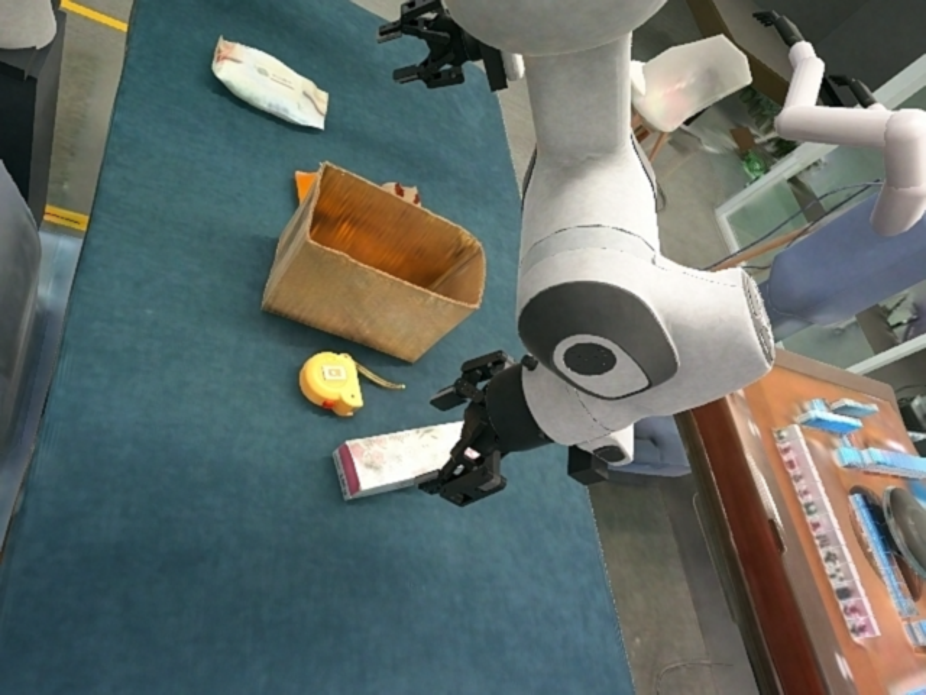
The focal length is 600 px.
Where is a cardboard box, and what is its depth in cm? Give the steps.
Position in the image: (340, 236)
Edge pixels: (284, 230), (466, 316)
Apparent size = sqrt((466 - 284)^2 + (316 - 230)^2) = 201 px
Actual size: about 25.9 cm
Distance = focal length * actual size / apparent size = 600 * 25.9 / 201 = 77.3 cm
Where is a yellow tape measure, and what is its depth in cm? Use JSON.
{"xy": [334, 385], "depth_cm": 72.9}
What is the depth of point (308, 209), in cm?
69.3
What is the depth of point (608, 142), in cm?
39.5
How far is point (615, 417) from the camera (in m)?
0.450
